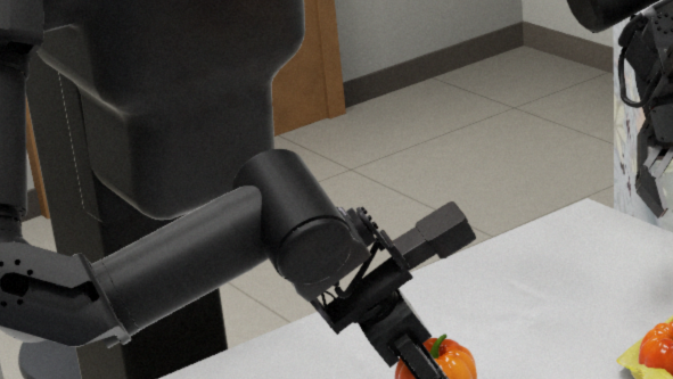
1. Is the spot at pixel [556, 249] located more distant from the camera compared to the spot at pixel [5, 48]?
yep
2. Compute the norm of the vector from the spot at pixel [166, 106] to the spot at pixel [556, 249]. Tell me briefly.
About 0.64 m.
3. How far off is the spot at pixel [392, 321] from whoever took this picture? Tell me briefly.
Roughly 1.49 m.
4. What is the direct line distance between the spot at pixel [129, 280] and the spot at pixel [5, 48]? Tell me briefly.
Estimated: 0.25 m.
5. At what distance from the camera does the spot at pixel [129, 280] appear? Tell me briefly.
1.35 m.
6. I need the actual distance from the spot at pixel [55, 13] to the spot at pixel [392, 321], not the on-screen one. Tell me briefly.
Estimated: 0.45 m.
